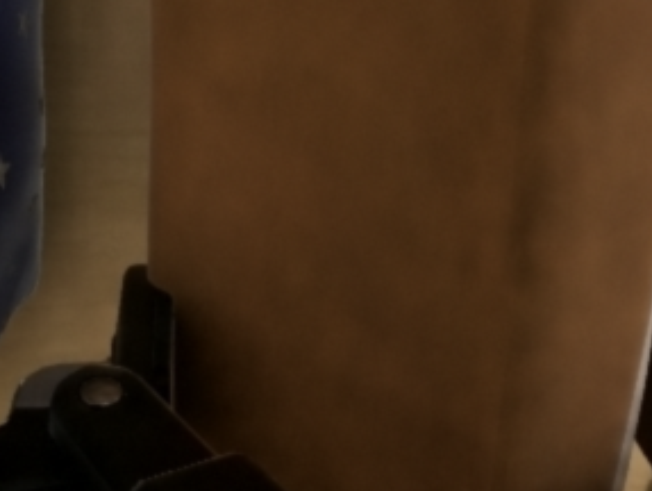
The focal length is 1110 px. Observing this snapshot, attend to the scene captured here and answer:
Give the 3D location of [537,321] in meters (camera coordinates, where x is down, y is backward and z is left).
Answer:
(0.007, -0.102, -0.019)

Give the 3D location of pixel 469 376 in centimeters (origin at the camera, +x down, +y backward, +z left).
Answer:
(1.2, -10.8, -1.3)

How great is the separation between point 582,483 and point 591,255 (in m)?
0.026

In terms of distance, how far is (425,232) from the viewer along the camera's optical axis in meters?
0.109

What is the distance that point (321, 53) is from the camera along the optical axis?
4.54 inches

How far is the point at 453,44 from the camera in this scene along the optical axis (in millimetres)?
100

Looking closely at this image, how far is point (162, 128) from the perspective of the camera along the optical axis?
14.2 centimetres

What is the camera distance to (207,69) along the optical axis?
0.132 m

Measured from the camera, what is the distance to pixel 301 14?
0.382 feet

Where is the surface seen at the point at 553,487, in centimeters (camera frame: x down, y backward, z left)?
(2.3, -11.2, -2.2)

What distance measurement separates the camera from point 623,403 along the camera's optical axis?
0.113 metres

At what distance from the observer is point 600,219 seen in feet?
0.331

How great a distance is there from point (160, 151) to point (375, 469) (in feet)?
0.162

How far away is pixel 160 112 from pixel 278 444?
4.5 centimetres

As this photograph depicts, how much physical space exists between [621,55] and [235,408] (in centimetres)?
7.2

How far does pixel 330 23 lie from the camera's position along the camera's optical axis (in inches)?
4.45
